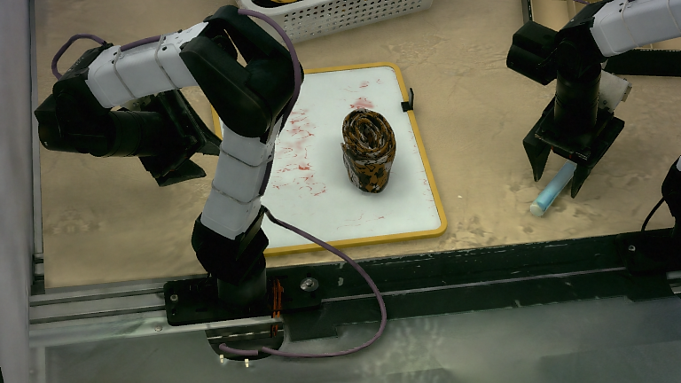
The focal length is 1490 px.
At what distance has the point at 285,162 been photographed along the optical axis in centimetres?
211.1

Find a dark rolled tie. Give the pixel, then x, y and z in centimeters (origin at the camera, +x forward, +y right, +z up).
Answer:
[383, 144], at (204.5, 5.9, 6.5)

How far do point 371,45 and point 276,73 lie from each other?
677mm

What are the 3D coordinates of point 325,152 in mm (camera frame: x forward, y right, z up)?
(2127, -21, 55)

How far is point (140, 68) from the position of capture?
5.566 feet

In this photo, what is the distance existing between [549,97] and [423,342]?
0.518m

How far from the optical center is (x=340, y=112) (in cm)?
218.7

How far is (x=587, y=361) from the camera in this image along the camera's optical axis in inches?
73.82

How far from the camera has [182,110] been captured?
190.9cm

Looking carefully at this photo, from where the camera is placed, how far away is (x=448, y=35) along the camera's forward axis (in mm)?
2326

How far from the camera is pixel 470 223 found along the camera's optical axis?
2.047m

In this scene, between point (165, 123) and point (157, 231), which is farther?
point (157, 231)

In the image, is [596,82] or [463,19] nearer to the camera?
[596,82]

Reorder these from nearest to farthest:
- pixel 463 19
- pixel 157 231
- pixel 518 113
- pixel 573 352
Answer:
pixel 573 352
pixel 157 231
pixel 518 113
pixel 463 19

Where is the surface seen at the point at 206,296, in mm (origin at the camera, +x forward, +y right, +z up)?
(1926, -173, -136)

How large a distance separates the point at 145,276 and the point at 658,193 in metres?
0.723

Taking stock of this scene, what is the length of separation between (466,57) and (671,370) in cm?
64.2

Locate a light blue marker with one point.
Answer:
(535, 208)

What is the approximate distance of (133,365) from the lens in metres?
1.855
